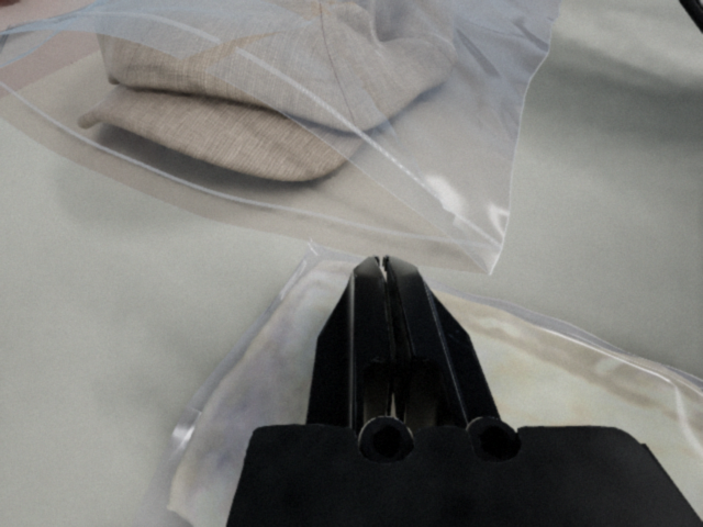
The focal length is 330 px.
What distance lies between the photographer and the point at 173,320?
12.7 centimetres

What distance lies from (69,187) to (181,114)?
86 millimetres

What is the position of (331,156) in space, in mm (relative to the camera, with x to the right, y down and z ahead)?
(-10, -52, 158)

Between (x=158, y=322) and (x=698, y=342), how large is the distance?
0.653 feet

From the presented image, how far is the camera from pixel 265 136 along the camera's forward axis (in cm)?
14.4

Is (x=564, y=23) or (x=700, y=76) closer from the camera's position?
(x=700, y=76)

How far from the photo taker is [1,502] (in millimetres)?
96

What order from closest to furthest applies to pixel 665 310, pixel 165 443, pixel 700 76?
pixel 165 443, pixel 665 310, pixel 700 76

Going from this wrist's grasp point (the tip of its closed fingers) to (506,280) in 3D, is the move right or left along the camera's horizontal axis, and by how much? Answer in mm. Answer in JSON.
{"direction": "right", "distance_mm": 54}

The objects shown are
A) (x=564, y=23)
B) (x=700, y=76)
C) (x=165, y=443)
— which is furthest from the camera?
(x=564, y=23)

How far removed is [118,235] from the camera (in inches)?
5.93

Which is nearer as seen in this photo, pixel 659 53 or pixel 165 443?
pixel 165 443

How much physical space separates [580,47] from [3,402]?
1.212 feet

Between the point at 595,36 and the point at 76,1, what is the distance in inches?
17.72

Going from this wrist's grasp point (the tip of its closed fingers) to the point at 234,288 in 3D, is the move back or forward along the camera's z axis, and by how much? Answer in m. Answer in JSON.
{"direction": "forward", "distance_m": 0.026}

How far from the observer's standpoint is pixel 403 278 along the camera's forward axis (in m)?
0.077

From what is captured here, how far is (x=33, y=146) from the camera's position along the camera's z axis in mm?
188

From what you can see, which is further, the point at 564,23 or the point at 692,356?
the point at 564,23

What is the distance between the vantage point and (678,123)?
0.185 m

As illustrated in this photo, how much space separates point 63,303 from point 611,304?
21.6 cm

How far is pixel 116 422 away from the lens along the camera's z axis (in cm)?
10.7

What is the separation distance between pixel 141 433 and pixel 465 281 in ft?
0.415

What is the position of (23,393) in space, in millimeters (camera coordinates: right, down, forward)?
(-113, 45, 113)

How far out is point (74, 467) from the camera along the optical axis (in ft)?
0.331

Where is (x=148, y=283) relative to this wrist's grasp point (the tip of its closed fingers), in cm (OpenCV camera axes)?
(-9.4, 0.9, 2.8)

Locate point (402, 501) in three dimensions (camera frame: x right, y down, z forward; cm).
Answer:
(0.4, 1.8, 2.4)

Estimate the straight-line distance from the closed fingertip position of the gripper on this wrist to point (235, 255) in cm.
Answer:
6.9
